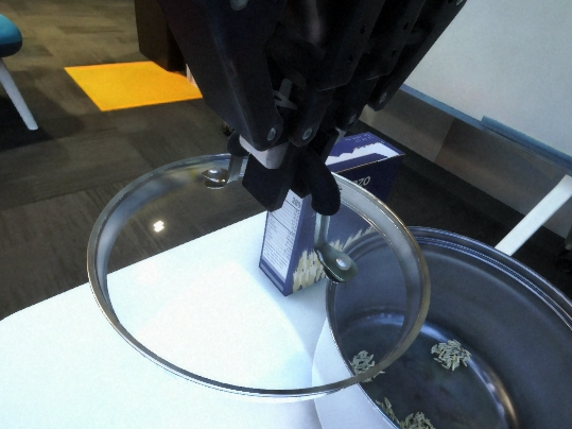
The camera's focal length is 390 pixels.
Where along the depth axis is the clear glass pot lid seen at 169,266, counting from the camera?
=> 160 millimeters.
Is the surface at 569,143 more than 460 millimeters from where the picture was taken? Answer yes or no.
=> Yes.
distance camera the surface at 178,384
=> 276 millimeters.
